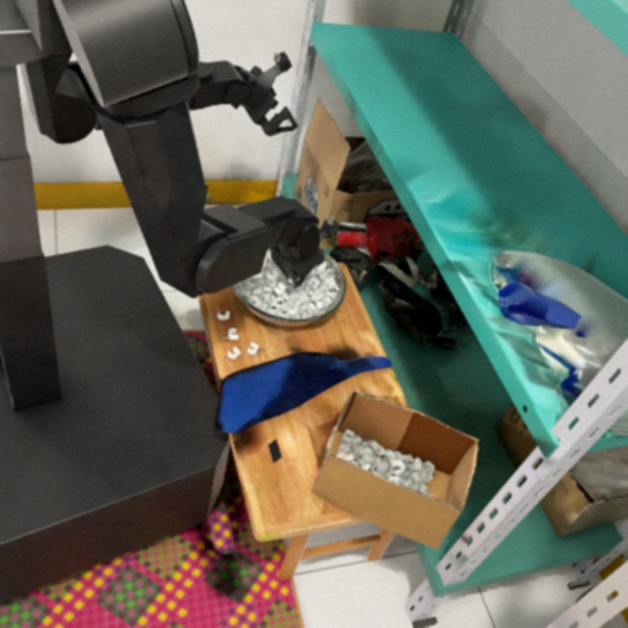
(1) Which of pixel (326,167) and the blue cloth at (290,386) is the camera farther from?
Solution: pixel (326,167)
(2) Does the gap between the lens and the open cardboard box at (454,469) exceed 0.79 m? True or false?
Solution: true
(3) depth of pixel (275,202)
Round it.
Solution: 1.2 m
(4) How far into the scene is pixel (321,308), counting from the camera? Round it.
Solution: 1.4 m
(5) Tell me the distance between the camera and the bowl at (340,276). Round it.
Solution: 1.4 m
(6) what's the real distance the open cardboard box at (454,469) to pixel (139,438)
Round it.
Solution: 0.6 m
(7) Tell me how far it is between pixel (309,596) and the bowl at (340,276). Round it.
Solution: 0.6 m
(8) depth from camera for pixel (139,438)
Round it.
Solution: 1.2 m
